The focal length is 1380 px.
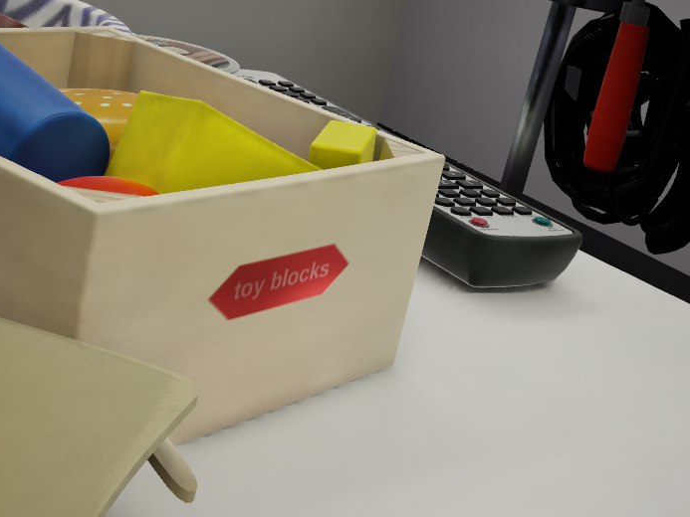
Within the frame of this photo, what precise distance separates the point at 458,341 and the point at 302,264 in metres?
0.102

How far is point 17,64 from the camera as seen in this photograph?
346mm

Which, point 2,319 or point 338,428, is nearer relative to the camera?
point 2,319

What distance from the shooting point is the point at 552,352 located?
16.97 inches

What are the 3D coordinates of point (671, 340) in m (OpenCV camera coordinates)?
(0.110, 0.028, 0.467)

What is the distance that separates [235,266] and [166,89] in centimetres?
12.7

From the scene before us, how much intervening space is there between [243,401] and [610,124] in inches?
18.92

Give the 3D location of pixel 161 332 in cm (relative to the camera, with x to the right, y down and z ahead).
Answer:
(-4.0, 1.6, 29.8)

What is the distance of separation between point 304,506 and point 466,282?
0.591ft

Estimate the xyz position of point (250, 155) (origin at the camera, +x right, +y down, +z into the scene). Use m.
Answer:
(-0.023, -0.025, 0.330)

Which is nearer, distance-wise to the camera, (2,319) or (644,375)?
(2,319)

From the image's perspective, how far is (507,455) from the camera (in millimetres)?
353

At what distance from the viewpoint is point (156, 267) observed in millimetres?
289

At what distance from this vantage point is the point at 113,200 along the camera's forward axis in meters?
0.278

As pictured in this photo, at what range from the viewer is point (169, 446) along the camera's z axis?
0.259m

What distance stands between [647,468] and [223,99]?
0.530 feet

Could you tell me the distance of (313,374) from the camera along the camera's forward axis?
357 millimetres

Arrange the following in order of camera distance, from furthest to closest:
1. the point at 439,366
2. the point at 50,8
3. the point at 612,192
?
the point at 612,192 → the point at 50,8 → the point at 439,366

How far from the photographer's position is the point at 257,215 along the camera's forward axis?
1.020ft

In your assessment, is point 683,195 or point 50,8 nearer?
point 50,8

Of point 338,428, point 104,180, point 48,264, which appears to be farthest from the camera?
point 338,428

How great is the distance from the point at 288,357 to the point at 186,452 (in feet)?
0.132

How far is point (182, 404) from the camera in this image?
221 mm
